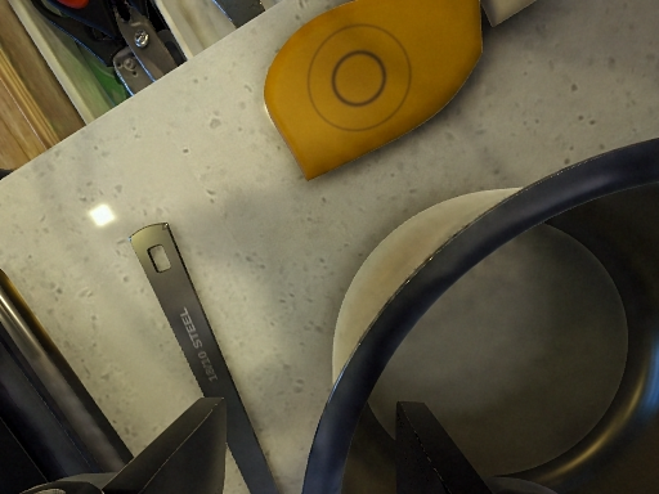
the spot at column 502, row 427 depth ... 17.6 cm.
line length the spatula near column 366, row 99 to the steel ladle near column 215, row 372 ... 15.2 cm.
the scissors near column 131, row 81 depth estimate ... 27.4 cm.
